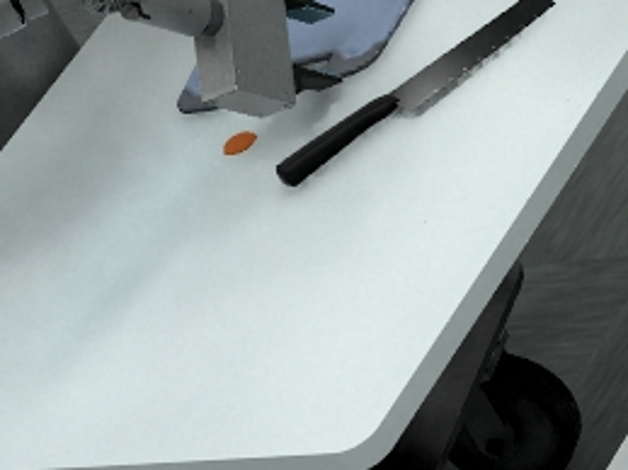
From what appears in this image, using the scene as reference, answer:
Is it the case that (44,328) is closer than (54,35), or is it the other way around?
(44,328)

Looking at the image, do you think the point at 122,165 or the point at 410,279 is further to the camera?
the point at 122,165

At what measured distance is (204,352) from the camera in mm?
3996

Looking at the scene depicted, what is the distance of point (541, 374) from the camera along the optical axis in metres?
4.966

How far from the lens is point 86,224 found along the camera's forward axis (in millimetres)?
4307

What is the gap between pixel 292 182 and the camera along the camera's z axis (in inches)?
163.46

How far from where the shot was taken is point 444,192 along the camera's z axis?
4.017 m

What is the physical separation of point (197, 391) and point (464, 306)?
256mm

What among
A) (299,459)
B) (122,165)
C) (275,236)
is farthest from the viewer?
(122,165)

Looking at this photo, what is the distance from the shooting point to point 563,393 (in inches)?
195.78

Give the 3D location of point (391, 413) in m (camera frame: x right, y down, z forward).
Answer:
(0.064, 0.147, 3.769)

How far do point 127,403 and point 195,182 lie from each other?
13.42 inches

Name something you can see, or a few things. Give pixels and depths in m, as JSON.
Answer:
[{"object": "black cleaver knife", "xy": [418, 95], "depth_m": 4.171}]

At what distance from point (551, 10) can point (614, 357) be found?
1.070 metres

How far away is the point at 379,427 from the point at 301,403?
11.1 centimetres

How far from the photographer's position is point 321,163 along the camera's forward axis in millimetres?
4161

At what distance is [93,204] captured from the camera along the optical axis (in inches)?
170.56

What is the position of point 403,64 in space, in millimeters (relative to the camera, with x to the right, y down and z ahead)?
(83, -159, 4252)
